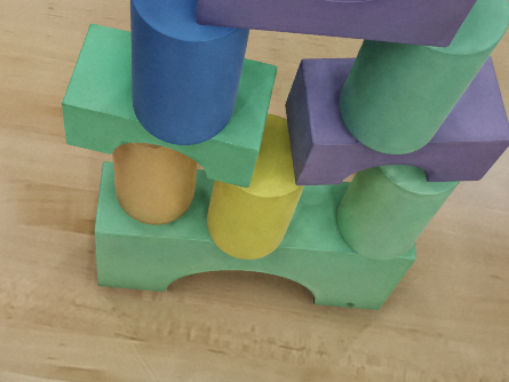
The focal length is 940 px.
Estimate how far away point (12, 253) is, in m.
0.512
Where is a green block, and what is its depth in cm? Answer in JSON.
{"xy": [370, 223], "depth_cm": 41.2}
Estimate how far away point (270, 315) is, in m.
0.500
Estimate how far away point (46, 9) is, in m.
0.598
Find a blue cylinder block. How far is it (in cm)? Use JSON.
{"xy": [183, 85], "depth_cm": 30.0}
